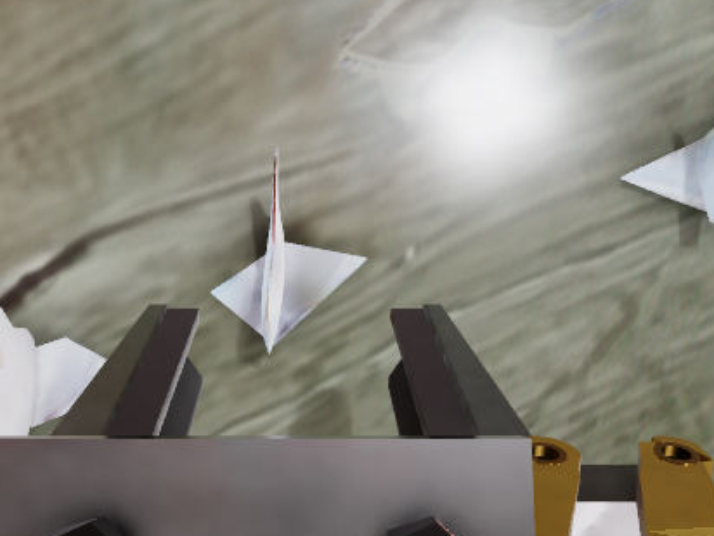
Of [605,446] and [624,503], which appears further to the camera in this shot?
[605,446]

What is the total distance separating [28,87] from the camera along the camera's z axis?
257mm

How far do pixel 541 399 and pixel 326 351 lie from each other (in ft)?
0.230

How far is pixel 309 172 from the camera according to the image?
0.261 m

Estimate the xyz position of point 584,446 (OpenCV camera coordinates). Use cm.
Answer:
(7.2, 5.7, 26.2)

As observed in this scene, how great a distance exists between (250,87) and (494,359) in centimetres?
11.8

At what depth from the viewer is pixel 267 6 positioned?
26.3 cm

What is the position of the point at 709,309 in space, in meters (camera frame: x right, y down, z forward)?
(0.113, 0.013, 0.267)

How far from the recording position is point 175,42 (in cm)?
26.1

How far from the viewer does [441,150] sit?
0.867 ft

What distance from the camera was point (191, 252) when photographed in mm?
258

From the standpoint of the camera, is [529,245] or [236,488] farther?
[529,245]

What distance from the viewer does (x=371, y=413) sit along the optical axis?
0.848ft

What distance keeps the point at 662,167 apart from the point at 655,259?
3.0cm

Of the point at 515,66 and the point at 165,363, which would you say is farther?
the point at 515,66

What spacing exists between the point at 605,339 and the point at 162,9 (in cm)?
17.9

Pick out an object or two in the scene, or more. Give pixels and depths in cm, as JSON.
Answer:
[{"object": "paper crane", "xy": [701, 165], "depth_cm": 26.3}]

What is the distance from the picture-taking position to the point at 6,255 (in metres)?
0.254
